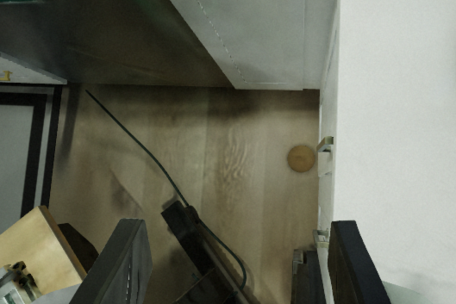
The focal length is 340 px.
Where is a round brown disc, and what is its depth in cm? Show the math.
Pixel: (300, 153)
Edges: (287, 158), (314, 158)
Size in the image = 314 − 287 = 27 px
Physical size ≈ 9.7 cm
Distance = focal length × physical size ÷ size in the image = 340 × 9.7 ÷ 27 = 122.1 cm
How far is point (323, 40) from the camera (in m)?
0.744
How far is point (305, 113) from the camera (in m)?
1.237
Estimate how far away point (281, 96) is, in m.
1.254
